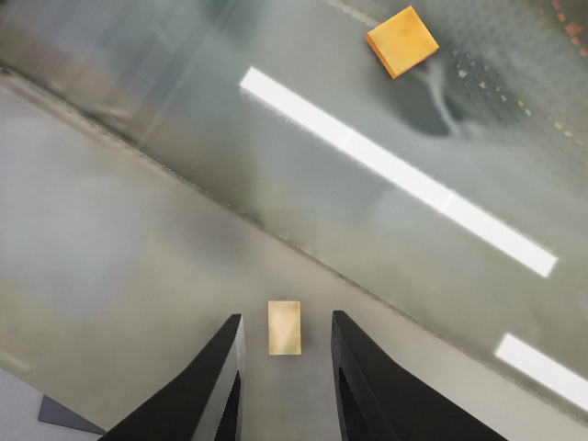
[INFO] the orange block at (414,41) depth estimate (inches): 5
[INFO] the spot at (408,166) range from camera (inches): 5
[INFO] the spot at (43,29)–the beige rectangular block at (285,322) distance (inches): 5
